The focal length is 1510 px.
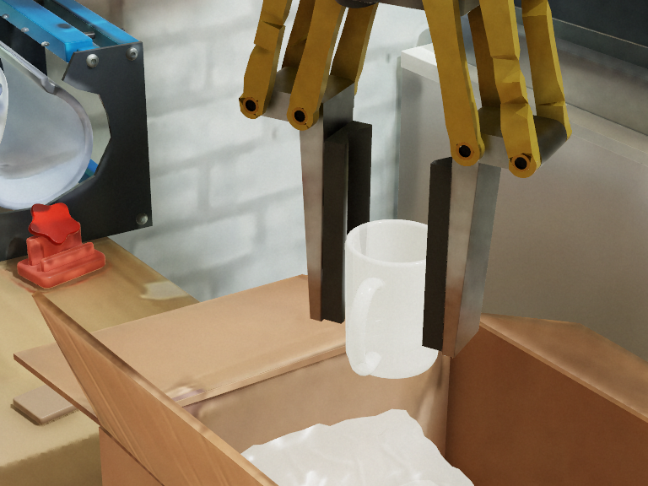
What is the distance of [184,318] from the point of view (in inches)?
28.50

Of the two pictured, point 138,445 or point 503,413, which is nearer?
point 138,445

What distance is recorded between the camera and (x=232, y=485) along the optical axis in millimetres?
479

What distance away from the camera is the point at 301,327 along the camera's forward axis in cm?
70.8

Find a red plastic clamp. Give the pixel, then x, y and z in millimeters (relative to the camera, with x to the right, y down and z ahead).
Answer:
(62, 247), at (-166, 3, 962)

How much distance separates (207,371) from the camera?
665 millimetres

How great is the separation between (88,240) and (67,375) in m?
0.347

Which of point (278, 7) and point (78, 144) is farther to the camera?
point (78, 144)

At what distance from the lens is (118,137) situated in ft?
3.233

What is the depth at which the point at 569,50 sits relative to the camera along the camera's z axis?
124.3cm

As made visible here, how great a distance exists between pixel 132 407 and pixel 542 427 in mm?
227

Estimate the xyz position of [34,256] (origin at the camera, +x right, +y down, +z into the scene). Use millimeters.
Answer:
(-181, 9, 947)

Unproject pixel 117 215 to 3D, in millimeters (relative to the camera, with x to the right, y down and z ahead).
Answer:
(-137, -18, 1007)

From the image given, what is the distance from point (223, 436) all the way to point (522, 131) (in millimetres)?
262

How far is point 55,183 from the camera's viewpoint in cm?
100.2

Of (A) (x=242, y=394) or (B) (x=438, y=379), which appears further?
(B) (x=438, y=379)

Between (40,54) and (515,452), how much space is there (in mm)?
561

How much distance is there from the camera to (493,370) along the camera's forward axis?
2.316 ft
